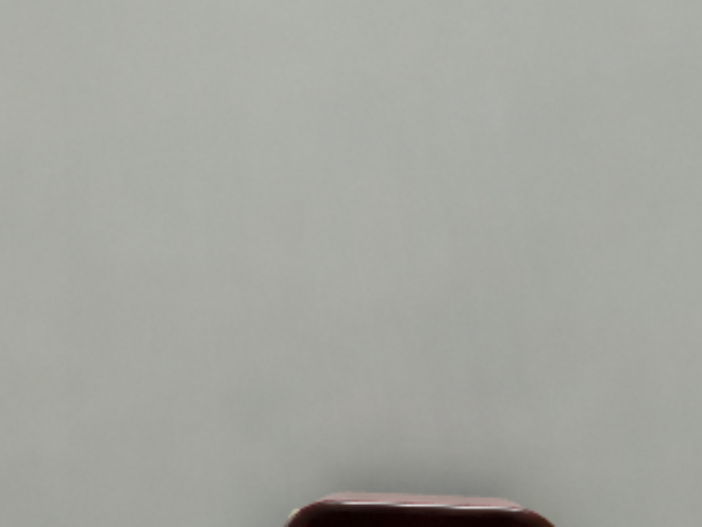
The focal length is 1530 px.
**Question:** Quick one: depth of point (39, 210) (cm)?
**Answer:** 29.8 cm.

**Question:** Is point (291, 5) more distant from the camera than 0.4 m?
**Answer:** No.

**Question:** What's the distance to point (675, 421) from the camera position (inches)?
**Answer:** 11.7 in.

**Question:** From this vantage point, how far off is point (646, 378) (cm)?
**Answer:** 29.8 cm.

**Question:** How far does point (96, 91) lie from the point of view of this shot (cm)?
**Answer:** 29.6 cm.

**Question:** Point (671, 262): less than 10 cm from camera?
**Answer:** No.

